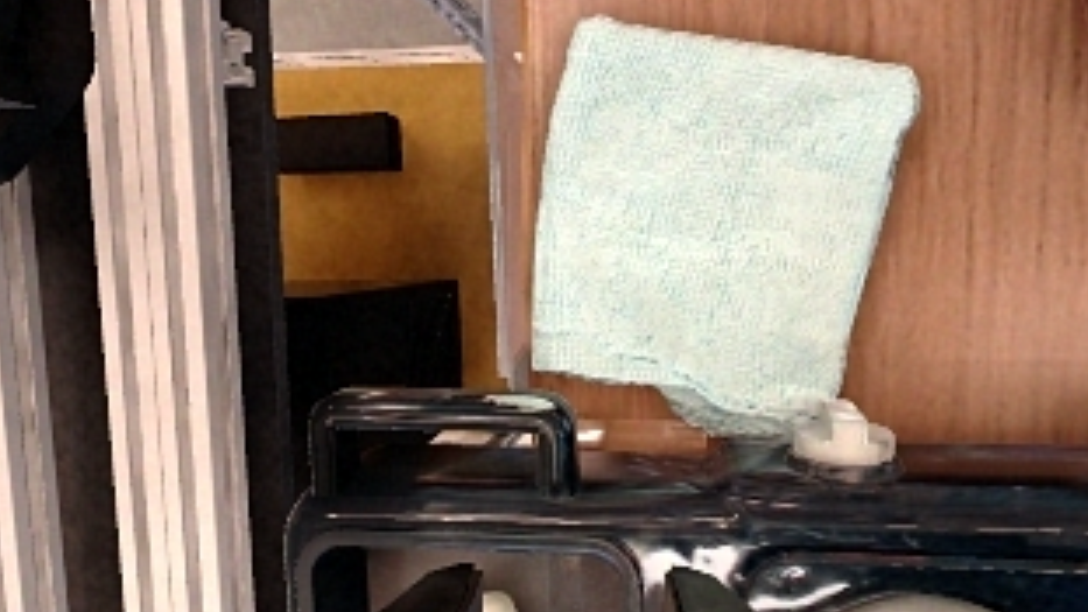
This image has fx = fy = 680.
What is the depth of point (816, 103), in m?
0.197
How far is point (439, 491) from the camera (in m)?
0.195
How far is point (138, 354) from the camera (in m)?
0.244
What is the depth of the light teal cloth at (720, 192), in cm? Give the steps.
Real span: about 11.6 cm
Opposite edges: (683, 418), (746, 42)
Span in pixels = sqrt((746 - 683)^2 + (418 - 42)^2) = 381 px
Depth = focal length * real span / span in pixels = 680 * 11.6 / 381 = 20.7 cm
